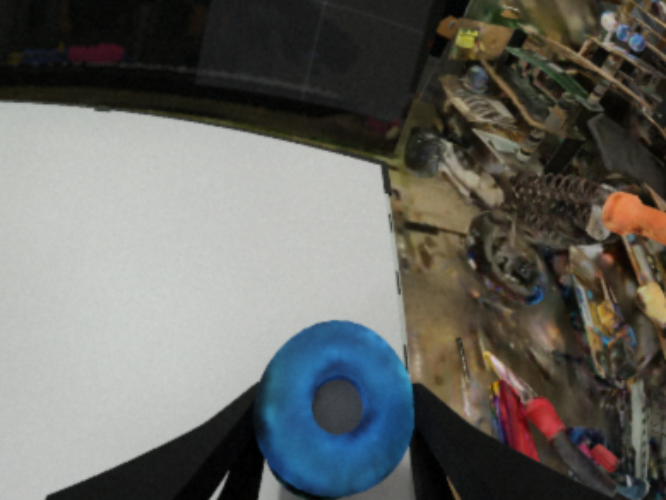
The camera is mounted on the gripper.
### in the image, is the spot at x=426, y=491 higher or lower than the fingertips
lower

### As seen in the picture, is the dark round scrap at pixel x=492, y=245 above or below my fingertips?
above

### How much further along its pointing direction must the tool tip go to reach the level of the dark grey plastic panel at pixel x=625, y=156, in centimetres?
~16.3 centimeters

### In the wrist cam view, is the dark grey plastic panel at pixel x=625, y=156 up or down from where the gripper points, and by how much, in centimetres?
up 8.0 centimeters

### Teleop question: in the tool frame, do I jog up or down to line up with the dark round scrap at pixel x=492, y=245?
down

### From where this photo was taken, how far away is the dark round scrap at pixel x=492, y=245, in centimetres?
~29.0 centimeters

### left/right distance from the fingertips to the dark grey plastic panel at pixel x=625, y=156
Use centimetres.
right 25.4 centimeters

